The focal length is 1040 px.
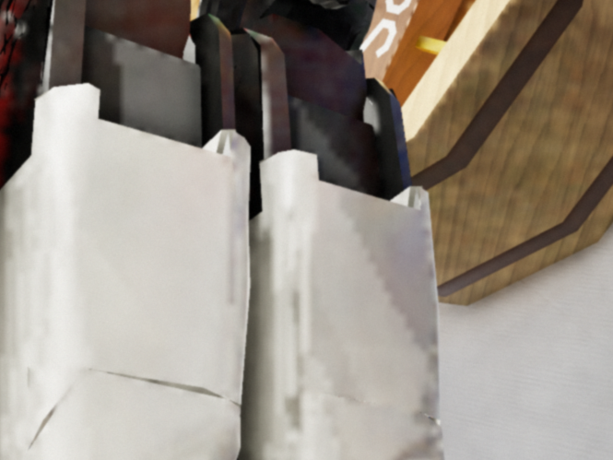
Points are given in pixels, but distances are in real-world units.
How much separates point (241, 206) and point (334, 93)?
0.03 meters

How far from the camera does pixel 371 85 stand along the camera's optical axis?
0.328 ft

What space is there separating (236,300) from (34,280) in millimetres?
13

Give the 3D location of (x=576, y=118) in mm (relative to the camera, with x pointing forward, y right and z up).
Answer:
(225, 58, 24)

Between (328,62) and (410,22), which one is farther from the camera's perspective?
(410,22)

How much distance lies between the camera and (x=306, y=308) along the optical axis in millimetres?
75

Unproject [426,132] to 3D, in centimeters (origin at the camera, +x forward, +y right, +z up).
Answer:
(20.5, 2.4, 1.9)

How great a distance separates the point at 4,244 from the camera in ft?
0.22

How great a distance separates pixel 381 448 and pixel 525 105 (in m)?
0.15

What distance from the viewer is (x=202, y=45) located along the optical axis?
0.09 metres

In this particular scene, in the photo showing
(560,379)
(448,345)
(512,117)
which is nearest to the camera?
(512,117)

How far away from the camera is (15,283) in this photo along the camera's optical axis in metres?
0.06

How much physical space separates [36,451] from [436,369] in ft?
0.11

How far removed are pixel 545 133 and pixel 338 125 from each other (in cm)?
13.7

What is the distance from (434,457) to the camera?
0.08m

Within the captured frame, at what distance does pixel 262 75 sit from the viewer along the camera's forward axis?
0.09 meters

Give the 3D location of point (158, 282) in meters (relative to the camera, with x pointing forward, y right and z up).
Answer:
(0.066, -0.009, -0.003)

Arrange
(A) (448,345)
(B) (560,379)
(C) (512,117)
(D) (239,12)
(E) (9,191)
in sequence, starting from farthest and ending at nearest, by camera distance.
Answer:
(A) (448,345)
(B) (560,379)
(C) (512,117)
(D) (239,12)
(E) (9,191)

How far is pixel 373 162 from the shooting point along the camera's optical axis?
95 millimetres

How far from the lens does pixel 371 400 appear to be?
0.07m

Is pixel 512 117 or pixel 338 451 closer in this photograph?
pixel 338 451

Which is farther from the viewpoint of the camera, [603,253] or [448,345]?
[448,345]

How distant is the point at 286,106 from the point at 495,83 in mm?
127
